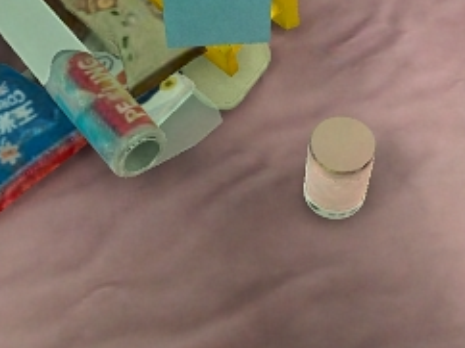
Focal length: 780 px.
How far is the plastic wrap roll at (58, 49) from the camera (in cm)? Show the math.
Actual size ≈ 4.4 cm
Edge pixels: (32, 73), (74, 36)
Size in the image = √((74 − 32)² + (73 − 36)²) = 56 px
Distance = focal length × actual size / size in the image = 780 × 4.4 / 56 = 61.3 cm
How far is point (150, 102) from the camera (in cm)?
65.9
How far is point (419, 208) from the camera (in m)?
0.635
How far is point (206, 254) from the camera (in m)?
0.598
